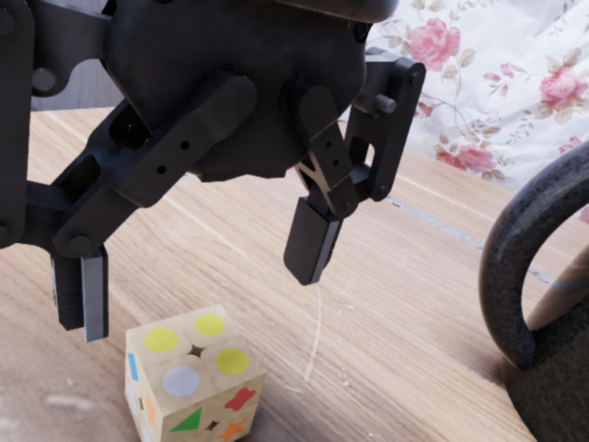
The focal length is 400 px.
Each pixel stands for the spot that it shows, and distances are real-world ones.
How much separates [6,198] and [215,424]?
13.9 cm

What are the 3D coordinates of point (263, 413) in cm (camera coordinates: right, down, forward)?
(-1.7, 10.7, 22.0)

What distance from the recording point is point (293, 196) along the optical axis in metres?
0.460

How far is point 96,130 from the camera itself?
0.122m

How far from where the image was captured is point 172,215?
1.209 ft

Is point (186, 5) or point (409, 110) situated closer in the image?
point (186, 5)

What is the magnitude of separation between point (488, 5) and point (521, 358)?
53.0 centimetres

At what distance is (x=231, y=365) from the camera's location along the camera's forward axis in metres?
0.183

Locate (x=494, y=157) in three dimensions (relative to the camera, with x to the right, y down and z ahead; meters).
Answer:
(0.336, -0.107, 0.663)

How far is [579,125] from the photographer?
0.579 metres

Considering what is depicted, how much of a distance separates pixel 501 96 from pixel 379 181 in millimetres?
559

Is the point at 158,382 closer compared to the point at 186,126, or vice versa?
the point at 186,126

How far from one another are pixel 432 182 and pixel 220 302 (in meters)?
0.438

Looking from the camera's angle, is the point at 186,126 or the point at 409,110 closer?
the point at 186,126

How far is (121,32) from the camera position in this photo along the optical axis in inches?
3.54

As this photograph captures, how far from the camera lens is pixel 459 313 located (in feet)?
1.118

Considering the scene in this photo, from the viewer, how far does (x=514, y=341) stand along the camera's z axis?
0.255m

